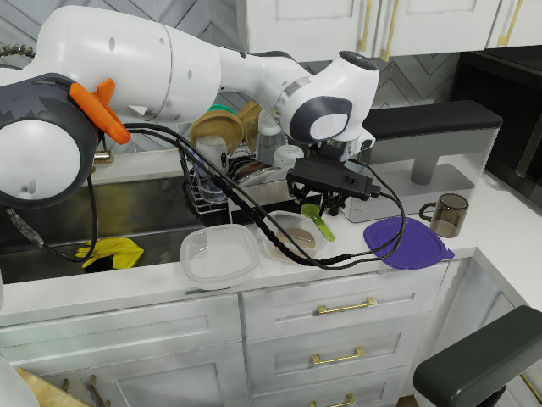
Query: Report the depth value at the point at x=64, y=98.
Result: 0.32 m
Query: Need depth of the point at x=174, y=114 from the camera.
Result: 0.43 m
Query: Can you tell how far the yellow rubber glove at x=129, y=255 is from the camera?
Result: 1.21 m
Query: Is the transparent brown mug at x=450, y=216 more than 0.67 m from where the picture was taken?
Result: yes
Query: Q: distance between the clear plastic container at x=206, y=252 and the transparent brown mug at x=450, y=216?
Result: 0.59 m
Query: Distance of the point at x=169, y=344 from camera < 0.4 m?
Result: no
Query: How distant is the yellow rubber glove at x=129, y=255 from the drawer at x=399, y=340?
Result: 0.88 m
Query: The green measuring spoon at x=313, y=214 is less than 0.37 m from camera, true?
Result: no
